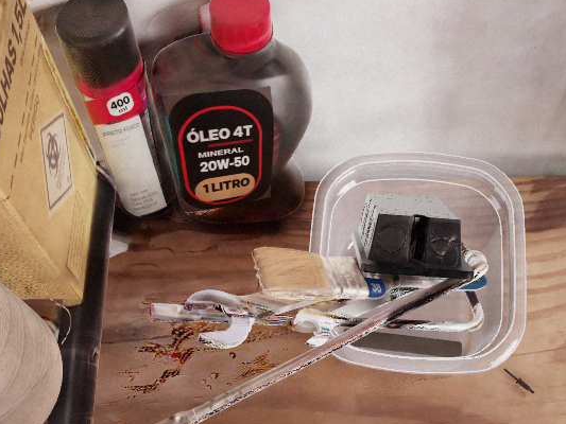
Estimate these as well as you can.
The camera is separated from the point at (170, 361) by 69.5 centimeters.
The range from the camera to the black plastic block at (391, 242) is 59.2 centimeters.
The segment joining the black plastic block at (391, 242) and the black oil bottle at (261, 124) has a length of 13.2 centimeters.
From the lens, the black oil bottle at (261, 124) is about 61.1 centimeters away.
The point at (92, 121) has a depth from the camera of 63.2 centimeters.
The distance between the camera and the point at (132, 98) comes out to 60.6 centimeters.
By my estimate, the point at (87, 24) is 55.6 centimeters from the camera.
The camera is separated from the point at (307, 419) by 66.9 centimeters.
